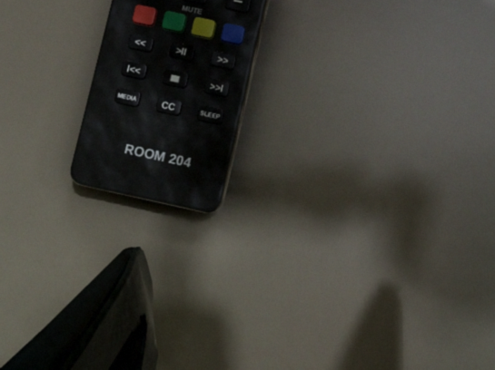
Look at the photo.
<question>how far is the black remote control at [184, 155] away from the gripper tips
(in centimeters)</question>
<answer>8.1 centimeters, roughly.</answer>
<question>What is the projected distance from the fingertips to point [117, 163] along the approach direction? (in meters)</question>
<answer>Approx. 0.062 meters.</answer>
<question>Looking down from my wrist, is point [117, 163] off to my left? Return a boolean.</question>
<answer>true</answer>
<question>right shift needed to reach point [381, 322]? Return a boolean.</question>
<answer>true</answer>
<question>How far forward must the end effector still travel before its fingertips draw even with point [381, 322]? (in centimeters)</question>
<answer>Roughly 3.7 centimeters ahead of the tips.</answer>
